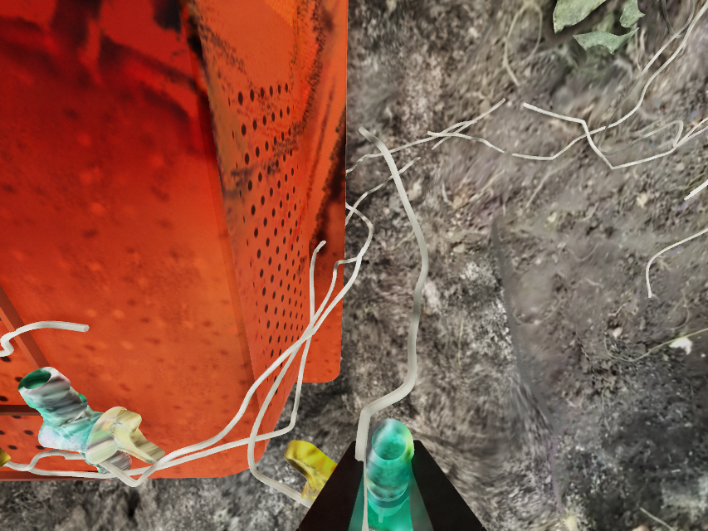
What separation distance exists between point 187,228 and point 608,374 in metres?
0.528

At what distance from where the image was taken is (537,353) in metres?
0.437

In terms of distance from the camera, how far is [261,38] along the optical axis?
0.164 m

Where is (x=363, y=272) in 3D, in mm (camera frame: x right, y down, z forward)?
(15, 9, 452)

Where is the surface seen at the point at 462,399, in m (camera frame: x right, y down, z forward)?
(0.144, 0.176, 0.450)

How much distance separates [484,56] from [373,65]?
4.32 inches

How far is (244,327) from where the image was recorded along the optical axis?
0.182m

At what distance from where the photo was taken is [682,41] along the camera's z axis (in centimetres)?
31.5

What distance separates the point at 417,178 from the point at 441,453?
0.388m

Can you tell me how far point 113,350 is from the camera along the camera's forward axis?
187 millimetres

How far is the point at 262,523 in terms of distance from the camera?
0.494 metres

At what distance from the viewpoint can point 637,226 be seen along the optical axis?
1.342ft

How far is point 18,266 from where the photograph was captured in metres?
0.160

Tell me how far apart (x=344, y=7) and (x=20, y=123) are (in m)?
0.169

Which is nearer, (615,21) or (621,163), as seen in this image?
(615,21)

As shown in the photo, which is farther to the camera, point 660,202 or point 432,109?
point 660,202

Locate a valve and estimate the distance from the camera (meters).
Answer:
(90, 433), 0.187 meters

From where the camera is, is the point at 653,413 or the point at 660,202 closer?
the point at 660,202
